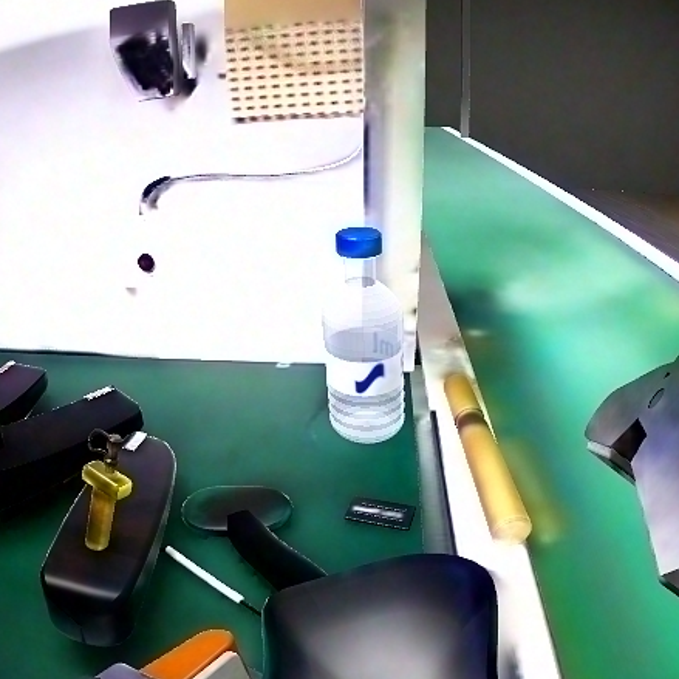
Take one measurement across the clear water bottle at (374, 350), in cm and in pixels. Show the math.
Actual span ≈ 6.5 cm
Edges: (324, 350), (403, 350)
Span in pixels = 403 − 324 = 79 px
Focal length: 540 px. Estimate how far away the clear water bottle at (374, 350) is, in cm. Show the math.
Depth = focal length × actual span ÷ span in pixels = 540 × 6.5 ÷ 79 = 44.4 cm
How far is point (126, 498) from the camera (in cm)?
32.4
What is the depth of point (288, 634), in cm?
26.2
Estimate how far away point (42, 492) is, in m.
0.381
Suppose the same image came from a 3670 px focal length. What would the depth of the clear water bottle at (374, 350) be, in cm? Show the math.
Depth = focal length × actual span ÷ span in pixels = 3670 × 6.5 ÷ 79 = 302.0 cm
